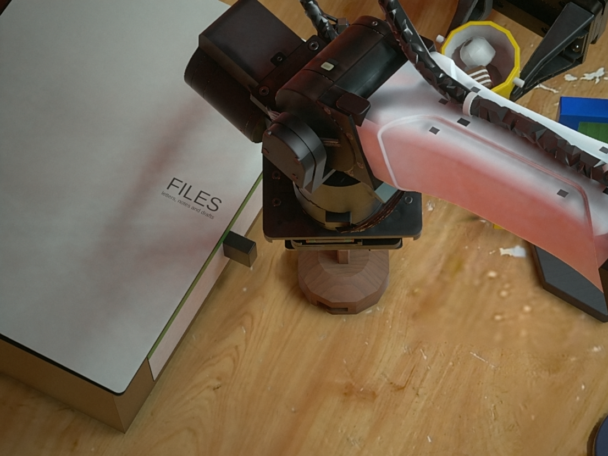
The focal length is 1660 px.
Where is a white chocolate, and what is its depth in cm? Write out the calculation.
Pixel: (479, 46)
Edges: (465, 63), (488, 42)
Span in pixels = √((488 − 465)² + (63 − 42)²) = 31 px
Real span ≈ 2.2 cm
Distance from the camera = focal length × real span ÷ span in pixels = 1660 × 2.2 ÷ 31 = 117.8 cm
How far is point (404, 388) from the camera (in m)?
1.200
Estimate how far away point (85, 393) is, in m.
1.147
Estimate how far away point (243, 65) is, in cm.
95.1
